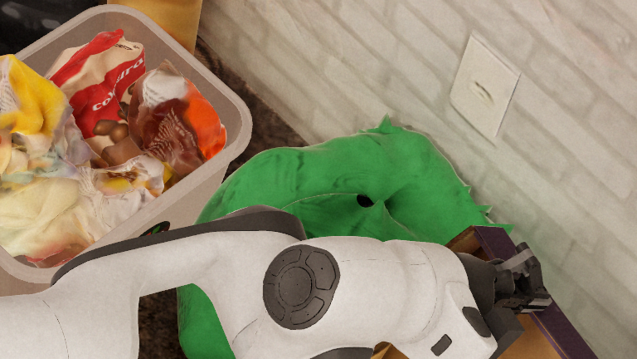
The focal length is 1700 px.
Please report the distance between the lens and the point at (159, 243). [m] 1.40 m
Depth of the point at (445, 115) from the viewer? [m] 2.02 m
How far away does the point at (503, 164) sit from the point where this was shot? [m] 1.98 m
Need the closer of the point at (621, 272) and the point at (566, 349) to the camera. the point at (566, 349)
